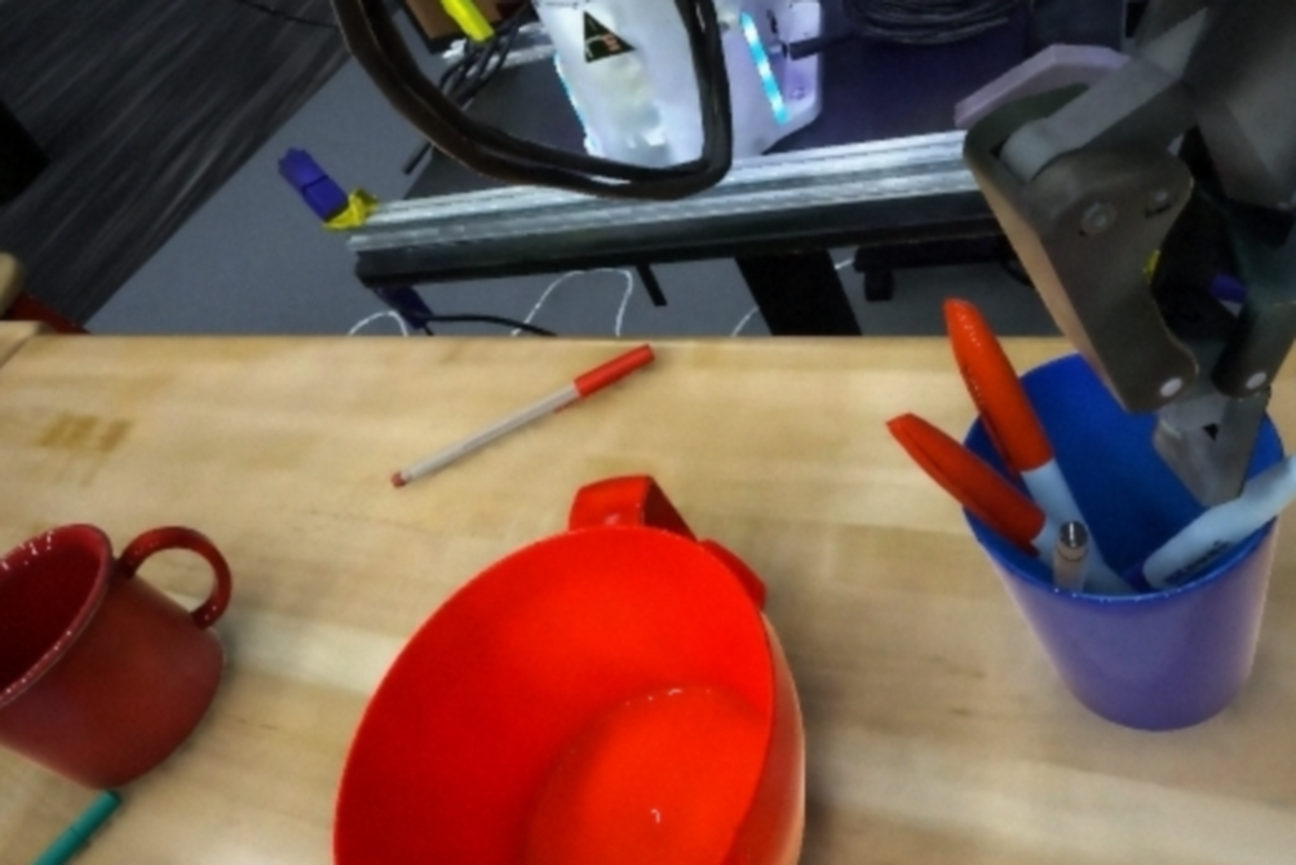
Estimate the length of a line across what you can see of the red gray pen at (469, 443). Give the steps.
Real size ≈ 10.4 cm
Endpoints: (391, 483), (576, 389)
Size in the image = √((576 - 391)² + (483 - 389)²) = 208 px
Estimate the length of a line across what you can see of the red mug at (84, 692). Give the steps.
Real size ≈ 11.0 cm
Endpoints: (82, 787), (89, 524)
Size in the image = √((89 - 82)² + (787 - 524)²) = 263 px
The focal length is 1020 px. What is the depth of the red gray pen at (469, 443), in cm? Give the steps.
Depth = focal length × real size / size in the image = 1020 × 10.4 / 208 = 51.0 cm
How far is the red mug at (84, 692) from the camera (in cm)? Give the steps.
Depth = focal length × real size / size in the image = 1020 × 11.0 / 263 = 42.7 cm
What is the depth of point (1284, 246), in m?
0.163
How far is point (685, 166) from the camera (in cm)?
29.0
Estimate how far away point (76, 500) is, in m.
0.616
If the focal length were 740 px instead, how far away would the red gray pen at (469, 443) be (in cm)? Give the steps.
Depth = focal length × real size / size in the image = 740 × 10.4 / 208 = 37.0 cm
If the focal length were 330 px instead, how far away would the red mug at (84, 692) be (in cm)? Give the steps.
Depth = focal length × real size / size in the image = 330 × 11.0 / 263 = 13.8 cm
